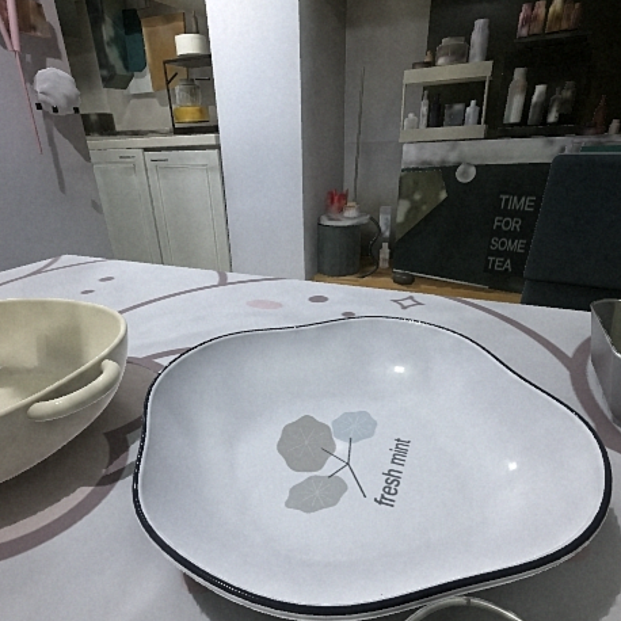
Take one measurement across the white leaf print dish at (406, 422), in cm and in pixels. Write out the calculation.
Actual size ~ 18.2 cm
Edges: (131, 497), (600, 437)
Size in the image = sqrt((600 - 131)**2 + (497 - 437)**2) = 473 px
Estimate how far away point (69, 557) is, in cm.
17.0
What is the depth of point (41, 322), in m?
0.309
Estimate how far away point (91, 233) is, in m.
1.025
